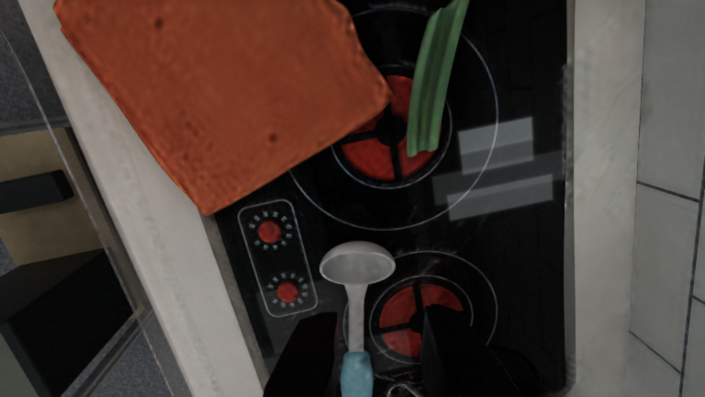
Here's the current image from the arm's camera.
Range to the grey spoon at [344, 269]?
19.3cm
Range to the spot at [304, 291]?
19.9cm
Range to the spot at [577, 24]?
16.8cm
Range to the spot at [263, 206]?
18.2cm
